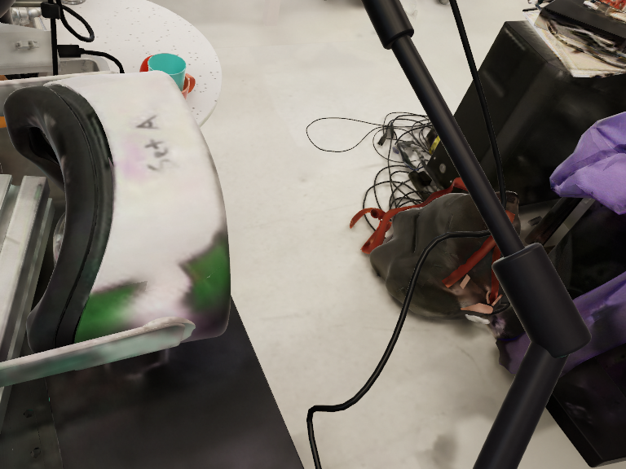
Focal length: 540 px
<question>which is nearer, the point at [391, 59] or the headset @ [143, 133]</question>
<answer>the headset @ [143, 133]</answer>
<question>which is nearer, the point at [480, 440] or the point at [369, 136]</question>
<answer>the point at [480, 440]</answer>
<question>which is nearer, the point at [418, 280] or the point at [14, 118]</question>
<answer>the point at [14, 118]</answer>
<question>how far away is the point at [117, 112] from the camera in this shot
Roughly is fine.</question>
<answer>~30 centimetres</answer>
<question>distance from camera to the point at [200, 311]? Roughly is fine.</question>
<answer>~28 centimetres</answer>
<question>Can you estimate how far the point at [200, 311] is from the headset @ [143, 133]? Roughly is fine.</question>
<answer>~10 centimetres</answer>
<question>Could you tell me how far apart the point at [480, 440] and the point at [369, 136] really are? Roughly is fine.</question>
<answer>~95 centimetres</answer>
